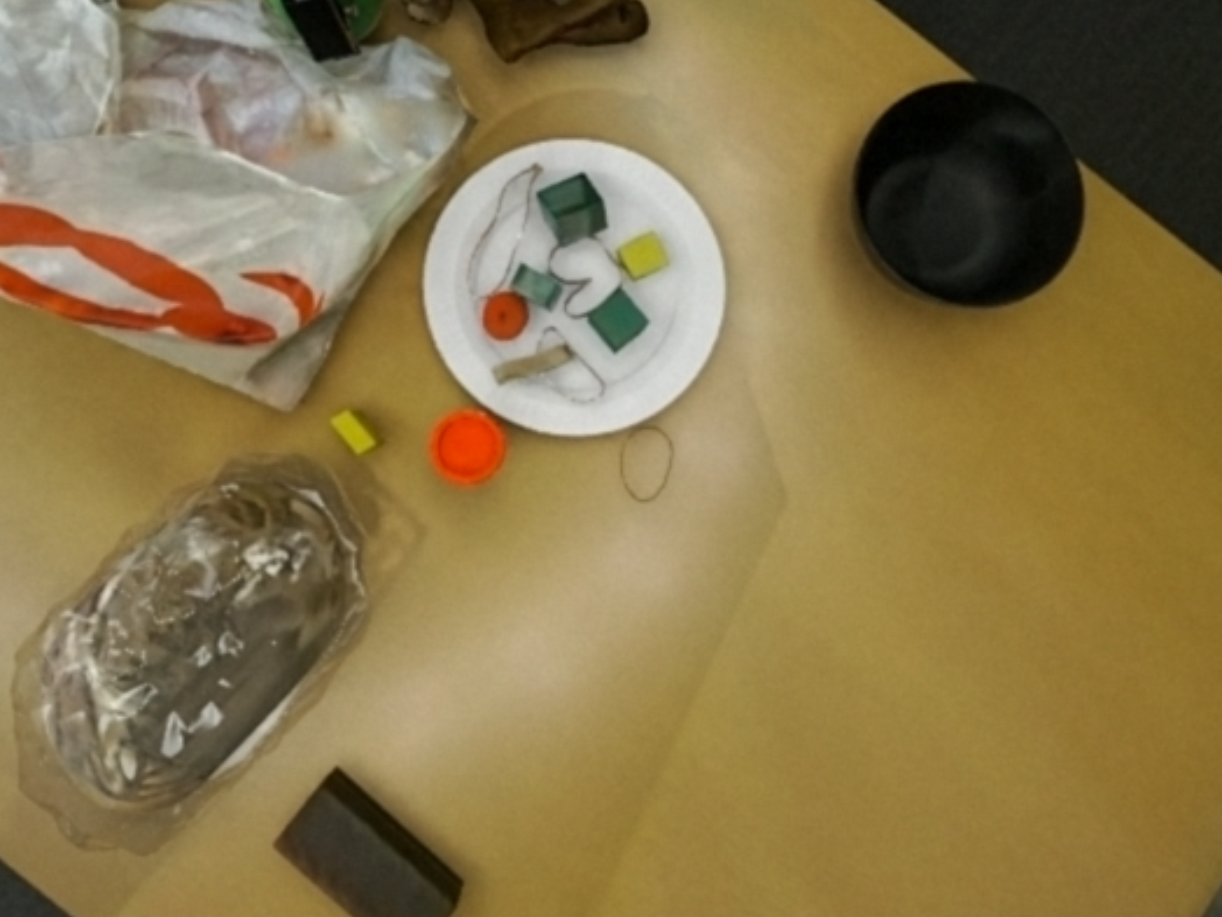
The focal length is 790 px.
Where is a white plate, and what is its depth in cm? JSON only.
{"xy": [654, 372], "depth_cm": 59.4}
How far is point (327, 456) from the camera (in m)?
0.588
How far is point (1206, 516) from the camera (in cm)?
62.8
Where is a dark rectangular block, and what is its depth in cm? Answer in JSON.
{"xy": [392, 859], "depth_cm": 53.8}
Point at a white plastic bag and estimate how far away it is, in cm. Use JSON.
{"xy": [162, 127], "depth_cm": 59.6}
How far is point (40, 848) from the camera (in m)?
0.553
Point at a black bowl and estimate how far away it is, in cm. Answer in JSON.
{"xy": [943, 192], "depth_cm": 63.1}
